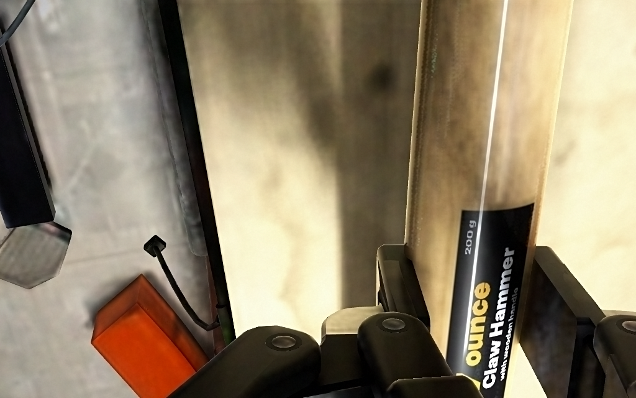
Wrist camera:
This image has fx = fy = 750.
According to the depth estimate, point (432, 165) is fourteen centimetres from the camera.
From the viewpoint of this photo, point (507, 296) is sixteen centimetres away.
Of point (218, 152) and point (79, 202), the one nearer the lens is point (218, 152).
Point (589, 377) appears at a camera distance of thirteen centimetres.
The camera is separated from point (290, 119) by nineteen centimetres.
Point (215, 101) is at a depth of nineteen centimetres.
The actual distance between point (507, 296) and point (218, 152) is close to eight centimetres.
